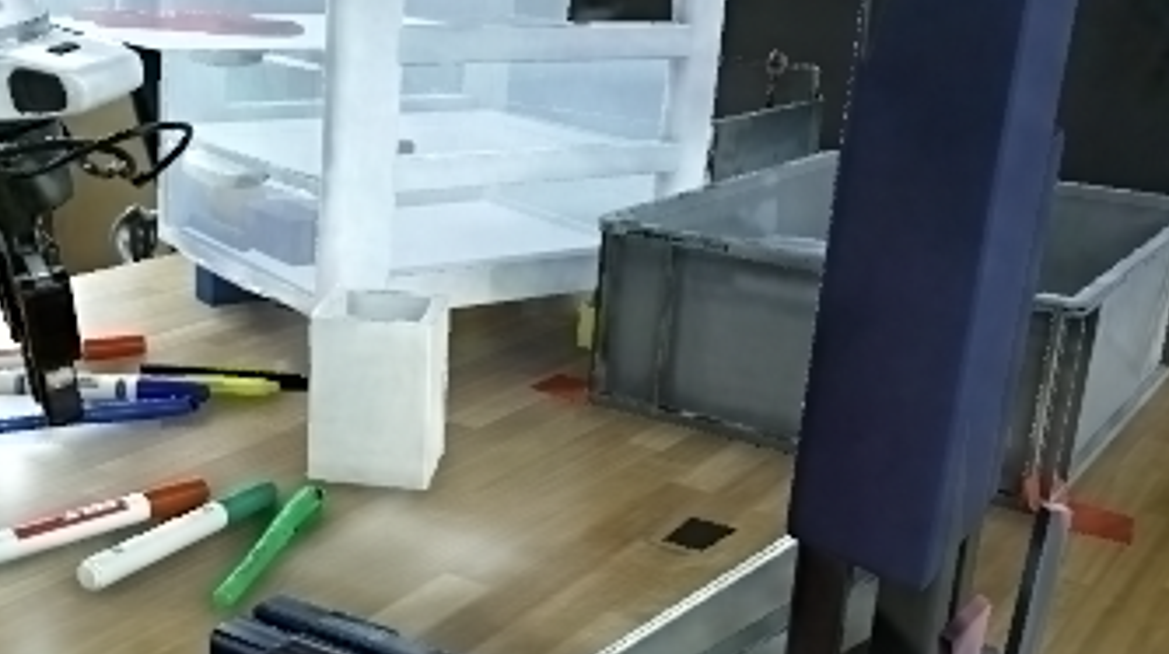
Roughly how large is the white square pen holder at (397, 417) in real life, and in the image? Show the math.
Physical span ≈ 11.4 cm
Opposite edges: (373, 486), (381, 290)
Span in the image = √((381 - 373)² + (486 - 290)²) = 196 px
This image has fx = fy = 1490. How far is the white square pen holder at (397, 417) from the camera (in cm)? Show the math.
Distance = focal length · physical span / span in the image = 1490 · 11.4 / 196 = 86.7 cm
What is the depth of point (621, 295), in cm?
94.3
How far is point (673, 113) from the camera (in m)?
1.043
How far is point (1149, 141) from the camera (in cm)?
169.7
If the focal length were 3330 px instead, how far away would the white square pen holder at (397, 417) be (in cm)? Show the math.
Distance = focal length · physical span / span in the image = 3330 · 11.4 / 196 = 193.7 cm
